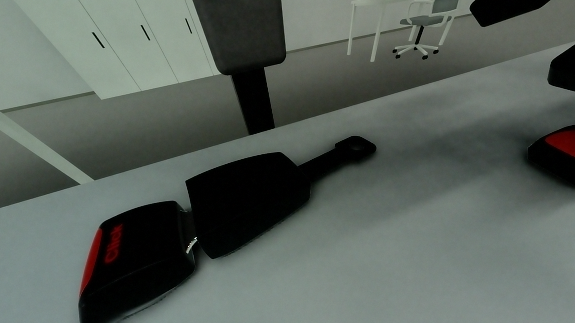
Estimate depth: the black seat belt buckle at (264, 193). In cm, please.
10.2 cm

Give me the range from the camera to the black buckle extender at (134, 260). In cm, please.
8.1 cm

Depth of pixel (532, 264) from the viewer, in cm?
8.8 cm

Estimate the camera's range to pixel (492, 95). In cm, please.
21.2 cm

